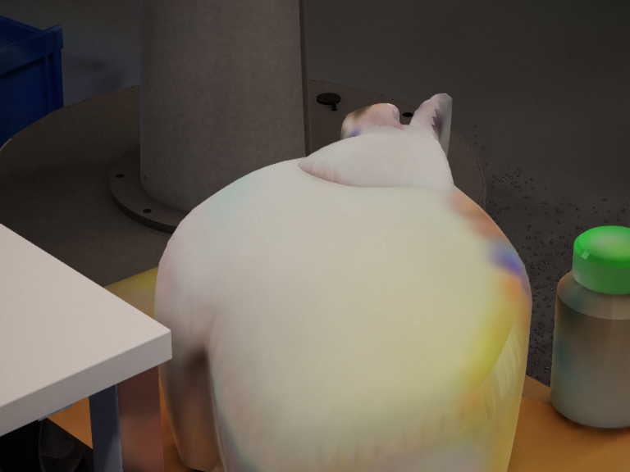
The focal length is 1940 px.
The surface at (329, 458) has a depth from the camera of 3.4 ft.
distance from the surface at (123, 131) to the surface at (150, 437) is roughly 3.5 ft
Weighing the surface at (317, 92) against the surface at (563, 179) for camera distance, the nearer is the surface at (317, 92).
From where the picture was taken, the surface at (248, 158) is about 6.4 ft away.
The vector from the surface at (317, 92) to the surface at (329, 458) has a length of 4.1 ft.
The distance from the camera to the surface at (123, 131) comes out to 7.1 ft.
